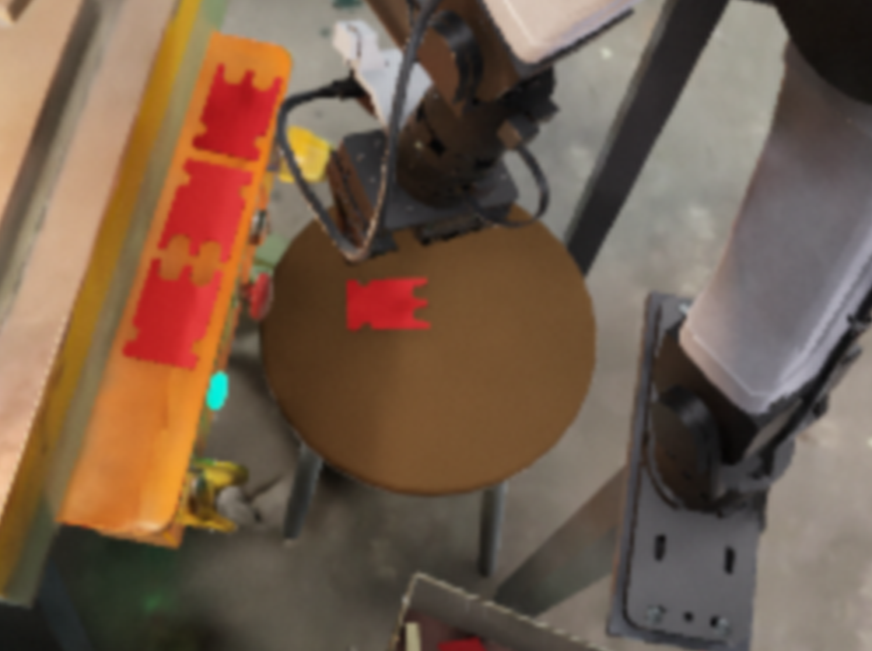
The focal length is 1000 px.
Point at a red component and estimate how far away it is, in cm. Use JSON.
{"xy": [187, 306], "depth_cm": 69.7}
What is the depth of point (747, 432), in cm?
44.8
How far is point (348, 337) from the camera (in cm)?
92.5
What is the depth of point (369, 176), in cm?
59.1
